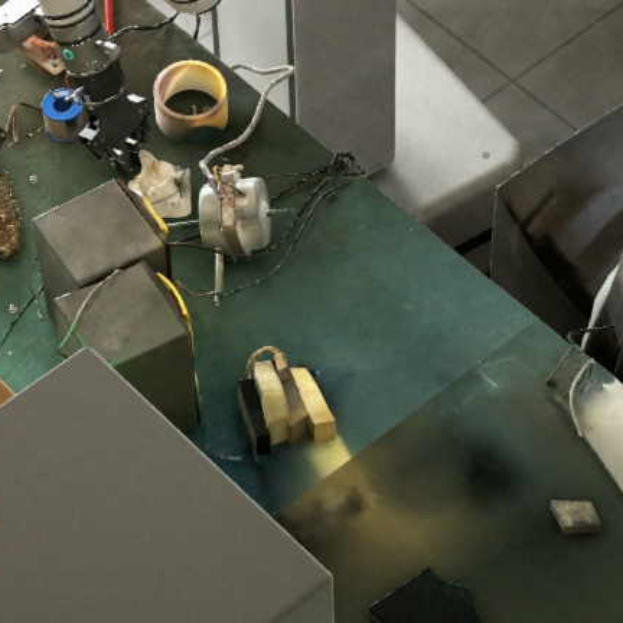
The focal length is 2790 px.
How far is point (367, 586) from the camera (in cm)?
283.0
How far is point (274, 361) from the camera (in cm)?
296.1
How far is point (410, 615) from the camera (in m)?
2.788
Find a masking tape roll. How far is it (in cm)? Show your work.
Pixel: (169, 85)
Endpoints: (191, 60), (191, 143)
Apparent size = 143 - 60 = 83 px
Real size: about 9.9 cm
Distance from the camera = focal length * real size / apparent size = 2790 * 9.9 / 83 = 332.8 cm
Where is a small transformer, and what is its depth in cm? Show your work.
Pixel: (279, 395)
Endpoints: (242, 412), (318, 387)
Apparent size = sqrt((318 - 242)^2 + (412 - 387)^2) = 80 px
Real size: about 8.5 cm
Distance from the camera = focal length * real size / apparent size = 2790 * 8.5 / 80 = 296.4 cm
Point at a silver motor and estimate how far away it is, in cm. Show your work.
Pixel: (247, 230)
Endpoints: (211, 247), (256, 177)
Apparent size = sqrt((256 - 211)^2 + (247 - 177)^2) = 83 px
Real size: about 9.2 cm
Distance from the camera = focal length * real size / apparent size = 2790 * 9.2 / 83 = 309.3 cm
